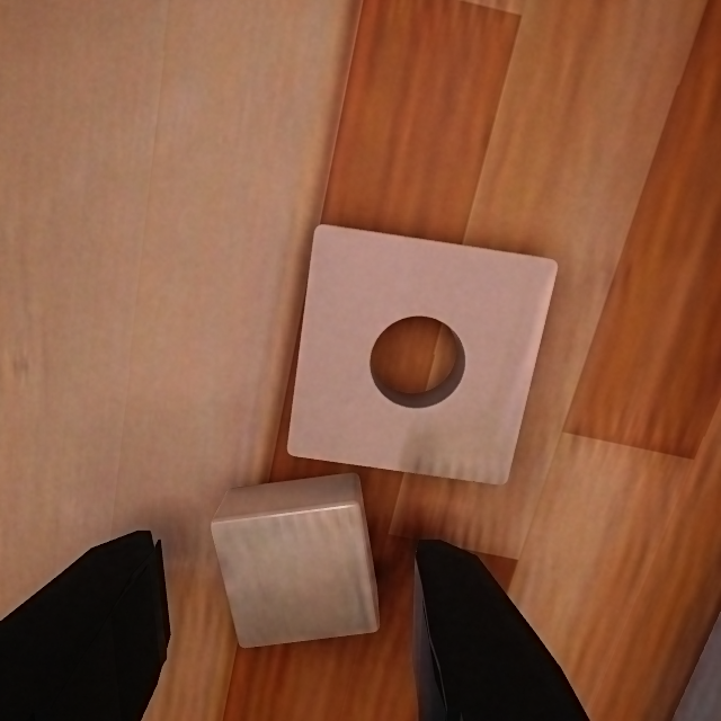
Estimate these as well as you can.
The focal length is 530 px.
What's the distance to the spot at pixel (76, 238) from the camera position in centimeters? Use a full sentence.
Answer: The range from the camera to the spot at pixel (76, 238) is 10.2 centimeters.
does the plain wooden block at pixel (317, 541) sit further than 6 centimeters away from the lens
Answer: Yes
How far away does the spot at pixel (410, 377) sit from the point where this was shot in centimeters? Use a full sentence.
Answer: The camera depth at the spot at pixel (410, 377) is 10.9 centimeters.
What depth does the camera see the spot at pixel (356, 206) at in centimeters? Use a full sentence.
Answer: The picture puts the spot at pixel (356, 206) at a depth of 10.0 centimeters.
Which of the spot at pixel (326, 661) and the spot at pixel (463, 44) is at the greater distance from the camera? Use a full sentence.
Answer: Of the spot at pixel (326, 661) and the spot at pixel (463, 44), the one sitting further away is the spot at pixel (326, 661).
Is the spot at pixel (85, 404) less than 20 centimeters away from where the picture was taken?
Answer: Yes
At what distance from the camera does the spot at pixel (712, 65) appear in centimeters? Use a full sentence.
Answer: Measured from the camera, the spot at pixel (712, 65) is 9.4 centimeters away.
